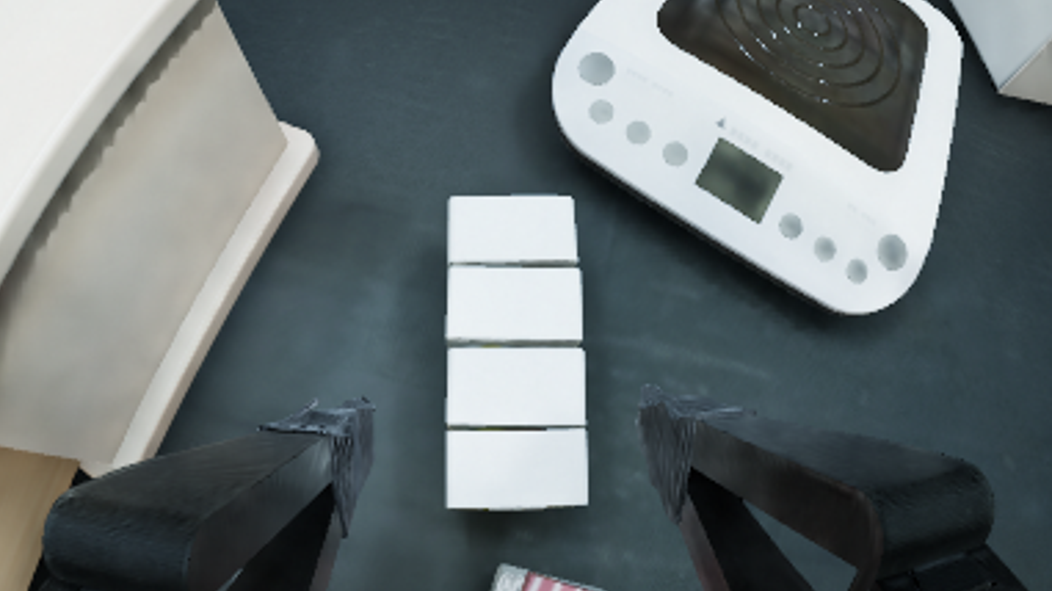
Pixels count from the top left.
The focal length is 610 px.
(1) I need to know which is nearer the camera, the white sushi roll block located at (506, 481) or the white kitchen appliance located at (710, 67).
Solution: the white sushi roll block
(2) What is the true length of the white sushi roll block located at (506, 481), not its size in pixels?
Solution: ~3.6 cm
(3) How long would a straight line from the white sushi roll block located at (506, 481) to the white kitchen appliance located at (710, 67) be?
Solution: ~15.8 cm
